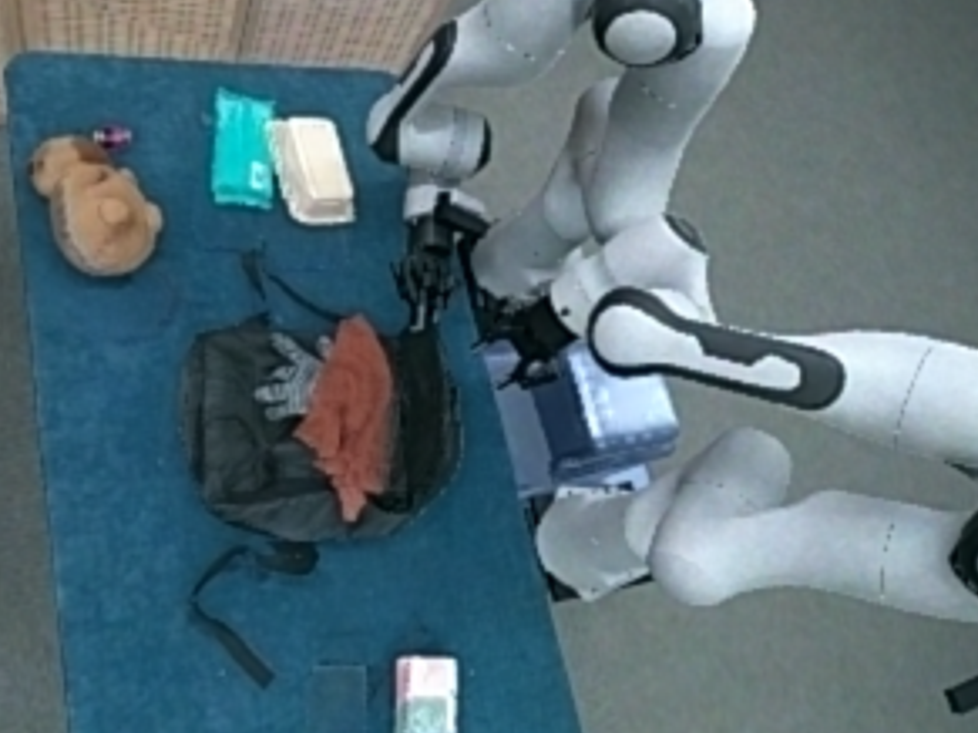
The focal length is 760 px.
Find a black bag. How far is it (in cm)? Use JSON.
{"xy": [263, 495], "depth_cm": 104.7}
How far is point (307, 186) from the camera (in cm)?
121.6
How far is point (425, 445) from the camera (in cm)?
110.9
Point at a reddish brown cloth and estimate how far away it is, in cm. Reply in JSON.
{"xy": [347, 398], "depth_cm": 112.6}
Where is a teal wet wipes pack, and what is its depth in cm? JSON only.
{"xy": [253, 173], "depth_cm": 122.2}
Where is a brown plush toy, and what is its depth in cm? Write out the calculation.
Pixel: (105, 223)
Opposite edges: (43, 144), (137, 265)
Size in pixels = √((137 − 43)² + (265 − 144)²) = 153 px
True size ≈ 20.3 cm
Depth = focal length × true size ÷ size in pixels = 760 × 20.3 ÷ 153 = 100.8 cm
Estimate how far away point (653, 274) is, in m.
0.878
